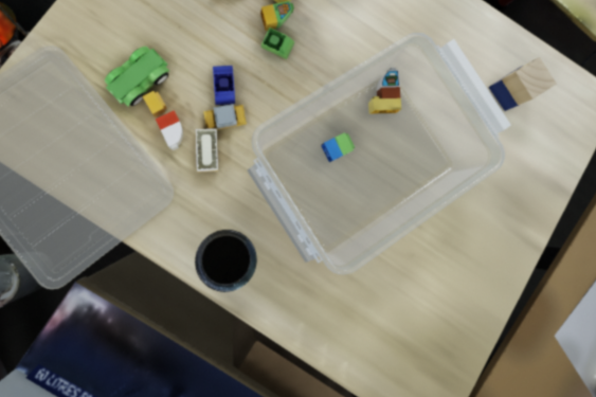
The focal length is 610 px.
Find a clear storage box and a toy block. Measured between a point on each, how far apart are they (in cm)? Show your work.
Clear storage box: pixel (360, 216), depth ≈ 98.7 cm
Toy block: pixel (391, 100), depth ≈ 99.5 cm
Offset across the image ≈ 19.7 cm
Depth offset = 99.5 - 98.7 = 0.8 cm
Total distance = sqrt(offset across the image^2 + depth offset^2) = sqrt(19.7^2 + 0.8^2) = 19.7 cm
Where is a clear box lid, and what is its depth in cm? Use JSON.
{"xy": [70, 132], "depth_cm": 93.8}
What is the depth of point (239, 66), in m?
1.00
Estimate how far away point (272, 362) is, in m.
1.08
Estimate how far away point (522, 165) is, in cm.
105.1
